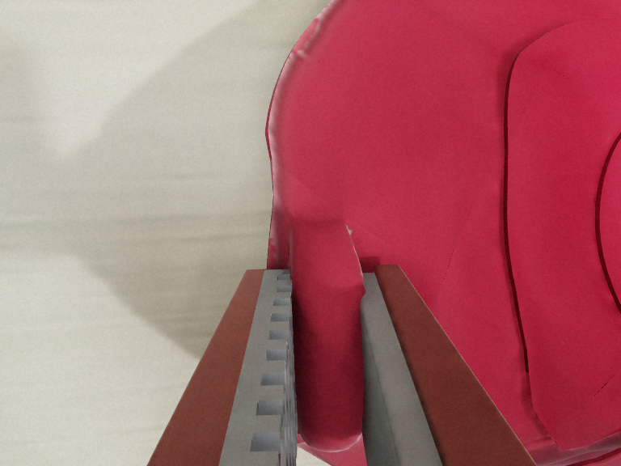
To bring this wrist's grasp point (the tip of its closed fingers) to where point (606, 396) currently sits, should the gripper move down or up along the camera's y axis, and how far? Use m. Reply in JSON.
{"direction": "down", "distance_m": 0.018}

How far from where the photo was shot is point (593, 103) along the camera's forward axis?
92 mm

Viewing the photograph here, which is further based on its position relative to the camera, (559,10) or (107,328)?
(107,328)

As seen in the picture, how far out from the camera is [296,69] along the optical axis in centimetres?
8.5

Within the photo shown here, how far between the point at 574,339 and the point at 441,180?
38 mm

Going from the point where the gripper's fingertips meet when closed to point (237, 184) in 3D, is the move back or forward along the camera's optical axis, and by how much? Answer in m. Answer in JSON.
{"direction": "forward", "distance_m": 0.046}

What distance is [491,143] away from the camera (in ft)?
0.289

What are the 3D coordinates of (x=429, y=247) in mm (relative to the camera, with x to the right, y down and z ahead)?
(19, 2, 79)

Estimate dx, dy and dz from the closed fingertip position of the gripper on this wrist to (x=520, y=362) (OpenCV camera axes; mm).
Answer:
(37, 10, 18)

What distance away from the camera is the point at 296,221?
0.222 feet

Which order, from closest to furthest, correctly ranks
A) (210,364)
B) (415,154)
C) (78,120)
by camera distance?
(210,364) < (415,154) < (78,120)

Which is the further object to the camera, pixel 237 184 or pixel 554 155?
pixel 237 184

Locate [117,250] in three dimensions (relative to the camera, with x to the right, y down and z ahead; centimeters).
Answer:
(-4.7, 0.4, 11.9)

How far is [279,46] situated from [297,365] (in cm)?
7.7

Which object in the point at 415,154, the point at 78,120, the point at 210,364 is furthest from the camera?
the point at 78,120

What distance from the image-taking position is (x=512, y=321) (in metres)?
0.088

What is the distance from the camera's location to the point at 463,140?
87 millimetres

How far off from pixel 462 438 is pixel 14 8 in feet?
0.379

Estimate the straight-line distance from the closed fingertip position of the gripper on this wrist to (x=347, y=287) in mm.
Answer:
15

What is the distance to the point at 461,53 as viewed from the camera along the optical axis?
3.74 inches

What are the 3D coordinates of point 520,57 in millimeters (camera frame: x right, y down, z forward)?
(40, -33, 94)

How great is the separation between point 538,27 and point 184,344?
0.109 m

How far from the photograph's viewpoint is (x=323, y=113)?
82mm

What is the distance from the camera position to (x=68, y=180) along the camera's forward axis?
11.3 cm

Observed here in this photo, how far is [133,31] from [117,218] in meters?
0.042

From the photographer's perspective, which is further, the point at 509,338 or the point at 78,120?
the point at 78,120
